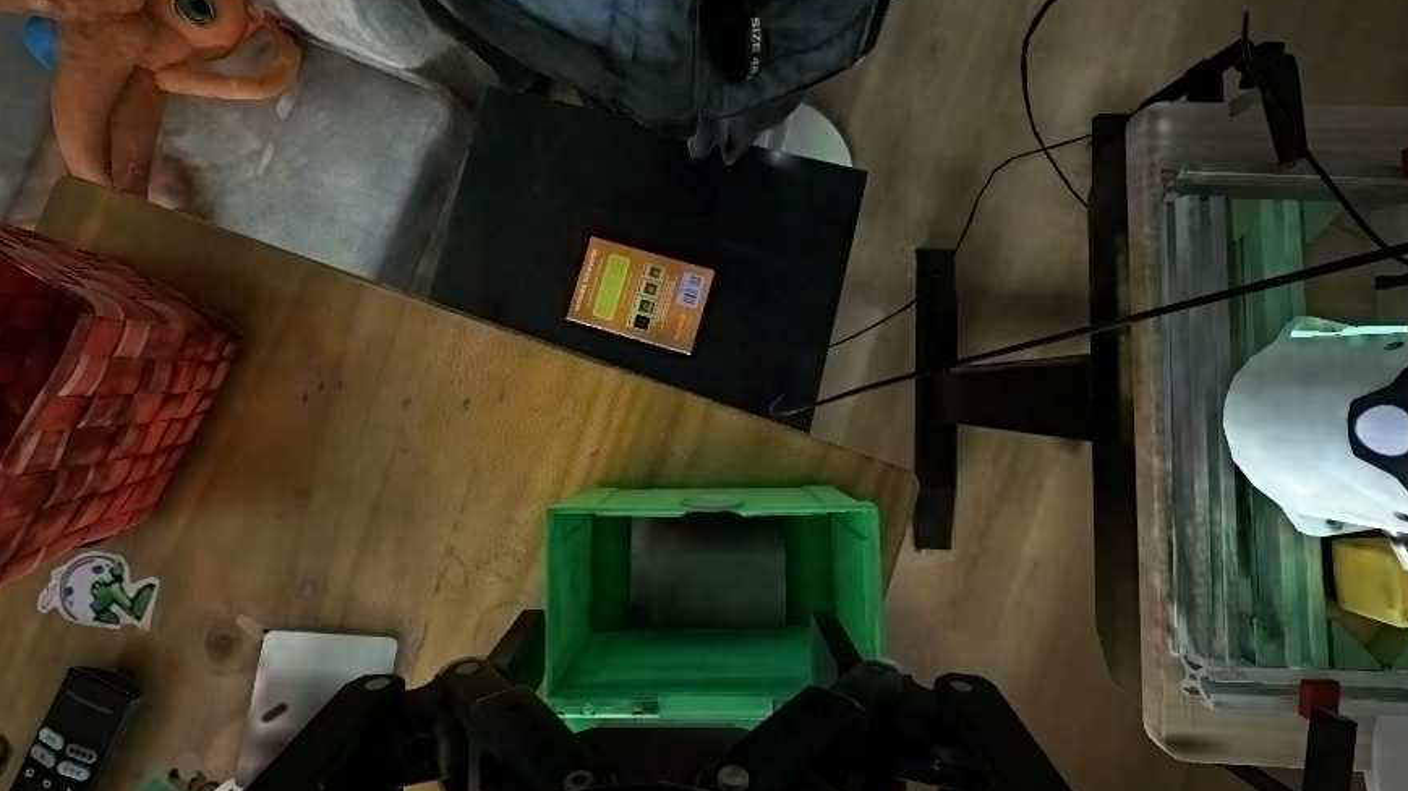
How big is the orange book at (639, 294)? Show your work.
True size ≈ 19.4 cm
Opposite edges: (578, 277), (702, 312)
Size in the image = √((702 - 578)² + (312 - 277)²) = 129 px
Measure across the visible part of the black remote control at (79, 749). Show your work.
True size ≈ 3.6 cm
Opposite edges: (39, 730), (108, 764)
Size in the image = √((108 - 39)² + (764 - 730)²) = 77 px
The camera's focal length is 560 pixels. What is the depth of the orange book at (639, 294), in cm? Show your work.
Distance = focal length · true size / size in the image = 560 · 19.4 / 129 = 84.2 cm
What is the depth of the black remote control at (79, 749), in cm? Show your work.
Distance = focal length · true size / size in the image = 560 · 3.6 / 77 = 26.2 cm
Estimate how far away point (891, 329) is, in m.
1.24
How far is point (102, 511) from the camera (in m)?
0.26
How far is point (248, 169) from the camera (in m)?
0.89
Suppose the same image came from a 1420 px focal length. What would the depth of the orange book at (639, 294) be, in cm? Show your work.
Distance = focal length · true size / size in the image = 1420 · 19.4 / 129 = 213.6 cm
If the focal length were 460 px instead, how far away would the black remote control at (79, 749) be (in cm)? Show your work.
Distance = focal length · true size / size in the image = 460 · 3.6 / 77 = 21.5 cm
